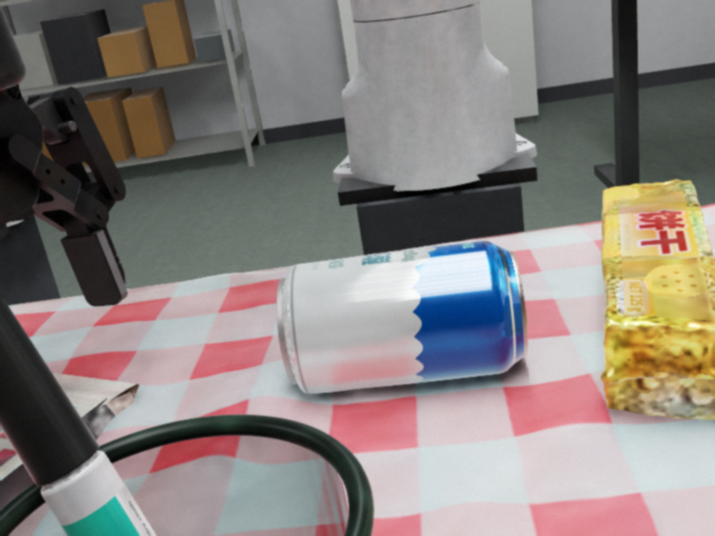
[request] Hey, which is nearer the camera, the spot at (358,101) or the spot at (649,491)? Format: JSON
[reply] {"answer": "spot at (649,491)"}
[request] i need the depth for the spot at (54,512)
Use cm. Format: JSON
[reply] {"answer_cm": 17.8}
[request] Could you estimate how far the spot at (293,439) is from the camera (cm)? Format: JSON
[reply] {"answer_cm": 19.4}
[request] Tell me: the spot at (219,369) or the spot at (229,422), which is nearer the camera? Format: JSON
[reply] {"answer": "spot at (229,422)"}
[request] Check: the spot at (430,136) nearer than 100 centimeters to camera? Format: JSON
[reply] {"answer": true}
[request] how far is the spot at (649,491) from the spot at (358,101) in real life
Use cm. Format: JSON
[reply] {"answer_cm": 46.5}
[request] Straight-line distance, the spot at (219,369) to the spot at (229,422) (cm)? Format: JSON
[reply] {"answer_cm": 21.8}
